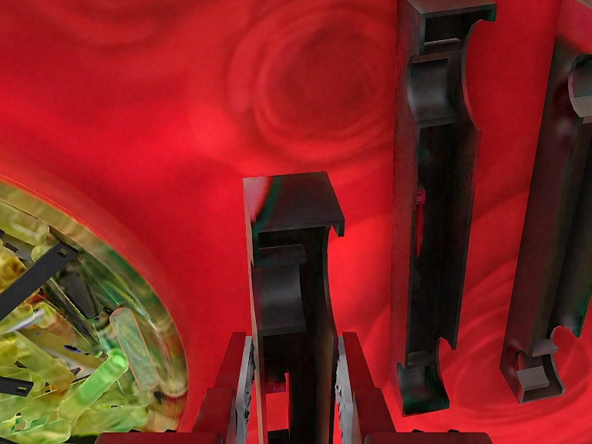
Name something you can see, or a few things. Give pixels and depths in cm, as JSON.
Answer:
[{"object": "small green level vial", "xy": [145, 374], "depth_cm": 25.3}, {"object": "retaining strip", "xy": [11, 298], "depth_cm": 22.5}, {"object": "black housing", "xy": [274, 258], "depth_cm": 16.2}]

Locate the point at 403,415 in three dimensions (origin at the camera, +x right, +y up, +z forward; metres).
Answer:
(0.052, -0.095, 0.305)

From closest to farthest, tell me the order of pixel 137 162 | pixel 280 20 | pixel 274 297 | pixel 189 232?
pixel 274 297 → pixel 280 20 → pixel 137 162 → pixel 189 232

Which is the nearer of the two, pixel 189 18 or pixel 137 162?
pixel 189 18

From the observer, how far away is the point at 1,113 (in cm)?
20.7

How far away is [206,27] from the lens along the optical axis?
0.661ft

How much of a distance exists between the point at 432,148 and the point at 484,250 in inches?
2.62

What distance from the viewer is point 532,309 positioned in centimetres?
28.2

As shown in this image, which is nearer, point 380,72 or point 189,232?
point 380,72

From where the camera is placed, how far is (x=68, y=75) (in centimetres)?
20.3

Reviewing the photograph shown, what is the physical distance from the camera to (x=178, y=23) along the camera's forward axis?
0.199 metres

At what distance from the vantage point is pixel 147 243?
248 mm

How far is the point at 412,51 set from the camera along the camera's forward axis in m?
0.199

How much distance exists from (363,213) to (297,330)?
0.090 m

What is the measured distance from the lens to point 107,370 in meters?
0.251

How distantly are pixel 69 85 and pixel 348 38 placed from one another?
0.308 ft

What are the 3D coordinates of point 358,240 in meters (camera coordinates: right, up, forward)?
(0.026, -0.008, 0.266)

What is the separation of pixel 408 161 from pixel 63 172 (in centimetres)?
12.3
